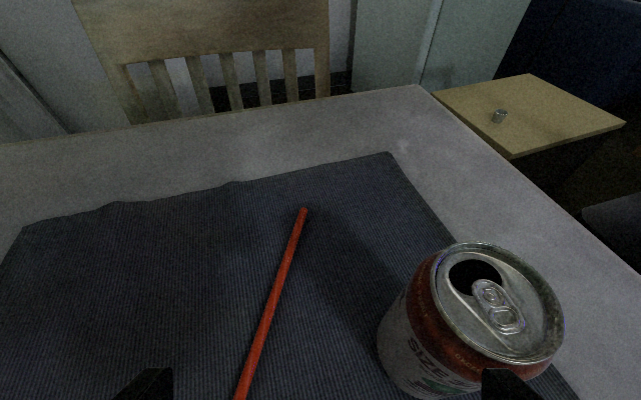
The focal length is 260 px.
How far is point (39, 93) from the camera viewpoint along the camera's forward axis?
4.355 ft

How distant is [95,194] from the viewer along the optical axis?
318 millimetres

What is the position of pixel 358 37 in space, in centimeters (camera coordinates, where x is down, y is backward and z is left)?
(-106.2, -169.0, -24.5)

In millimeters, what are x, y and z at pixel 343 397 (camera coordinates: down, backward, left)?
(144, -188, -16)

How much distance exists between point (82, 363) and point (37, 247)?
0.148 metres

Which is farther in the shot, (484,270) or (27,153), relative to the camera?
(27,153)

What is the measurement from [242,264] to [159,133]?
0.919 feet

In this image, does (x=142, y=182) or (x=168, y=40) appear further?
(x=168, y=40)

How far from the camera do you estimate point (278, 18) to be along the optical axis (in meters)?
0.494

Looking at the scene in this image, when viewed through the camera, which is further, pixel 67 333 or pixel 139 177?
pixel 139 177

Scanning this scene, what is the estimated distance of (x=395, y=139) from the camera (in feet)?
1.296

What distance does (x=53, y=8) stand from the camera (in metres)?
1.119

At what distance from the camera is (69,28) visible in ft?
3.868

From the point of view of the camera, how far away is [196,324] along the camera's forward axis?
8.65 inches

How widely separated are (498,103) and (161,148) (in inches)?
53.03

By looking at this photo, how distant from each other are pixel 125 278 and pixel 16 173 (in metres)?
0.259

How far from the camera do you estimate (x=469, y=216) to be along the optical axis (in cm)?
30.0

